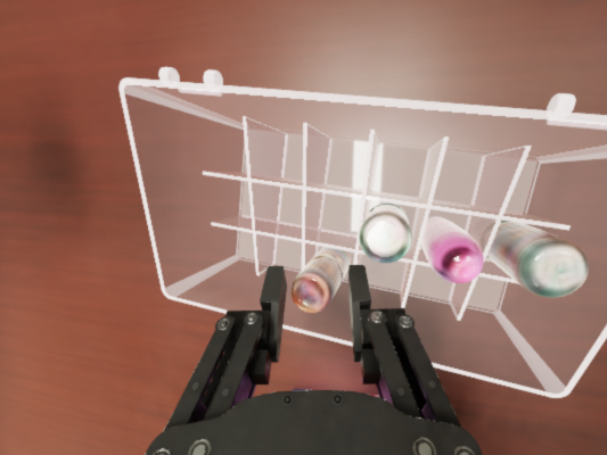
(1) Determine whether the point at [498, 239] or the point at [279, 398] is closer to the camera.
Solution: the point at [279, 398]
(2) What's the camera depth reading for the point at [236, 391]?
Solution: 0.093m
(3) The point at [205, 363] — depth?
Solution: 0.100m
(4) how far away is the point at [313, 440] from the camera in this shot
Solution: 0.079m
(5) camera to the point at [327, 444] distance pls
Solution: 0.078m
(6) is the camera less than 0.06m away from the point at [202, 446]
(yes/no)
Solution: no
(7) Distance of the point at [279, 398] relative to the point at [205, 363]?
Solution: 0.029m
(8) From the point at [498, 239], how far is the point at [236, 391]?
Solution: 0.119m
